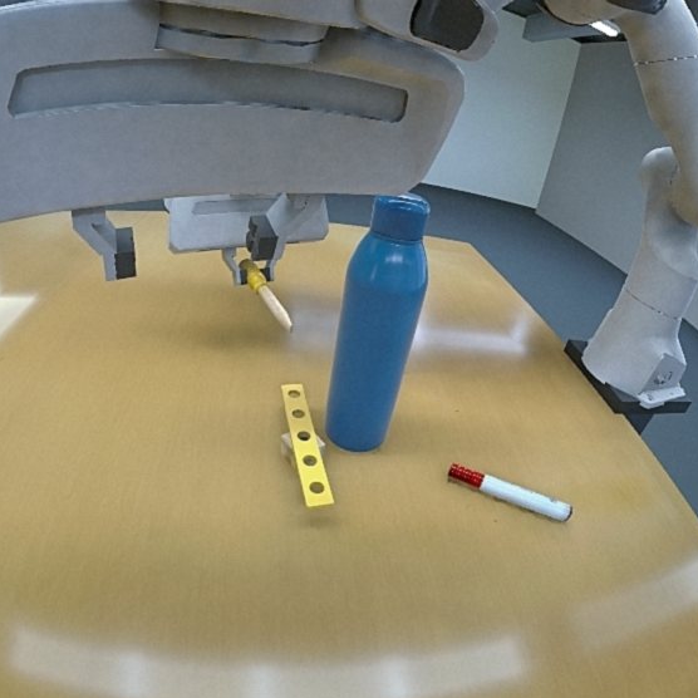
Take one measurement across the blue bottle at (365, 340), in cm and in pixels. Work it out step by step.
Actual size ≈ 6.4 cm
Edge pixels: (336, 335), (410, 349)
Apparent size = √((410 − 336)² + (349 − 335)²) = 75 px
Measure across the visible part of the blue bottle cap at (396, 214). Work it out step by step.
Actual size ≈ 4.2 cm
Edge pixels: (373, 210), (427, 220)
Apparent size = √((427 − 373)² + (220 − 210)²) = 55 px
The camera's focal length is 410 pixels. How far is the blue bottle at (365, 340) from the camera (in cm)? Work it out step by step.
Depth = focal length × actual size ÷ apparent size = 410 × 6.4 ÷ 75 = 35.0 cm
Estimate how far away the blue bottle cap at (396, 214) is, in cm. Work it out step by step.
Depth = focal length × actual size ÷ apparent size = 410 × 4.2 ÷ 55 = 31.3 cm
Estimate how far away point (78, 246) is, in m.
0.695
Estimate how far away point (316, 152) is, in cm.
14.4
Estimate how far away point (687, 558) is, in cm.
33.9
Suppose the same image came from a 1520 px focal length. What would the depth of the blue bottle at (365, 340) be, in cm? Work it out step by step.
Depth = focal length × actual size ÷ apparent size = 1520 × 6.4 ÷ 75 = 129.7 cm
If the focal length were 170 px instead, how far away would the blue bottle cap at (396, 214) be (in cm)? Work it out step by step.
Depth = focal length × actual size ÷ apparent size = 170 × 4.2 ÷ 55 = 13.0 cm
